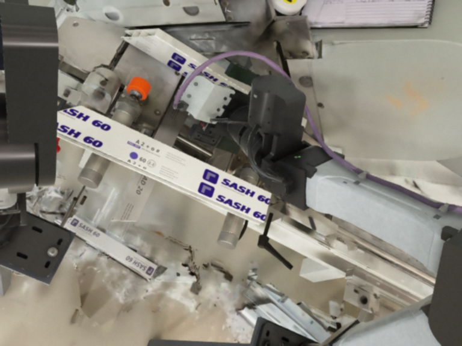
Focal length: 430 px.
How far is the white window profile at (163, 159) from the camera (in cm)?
70.5
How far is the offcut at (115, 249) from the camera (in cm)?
154.4
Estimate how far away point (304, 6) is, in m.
0.74
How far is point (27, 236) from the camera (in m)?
0.60
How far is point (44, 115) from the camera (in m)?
0.25
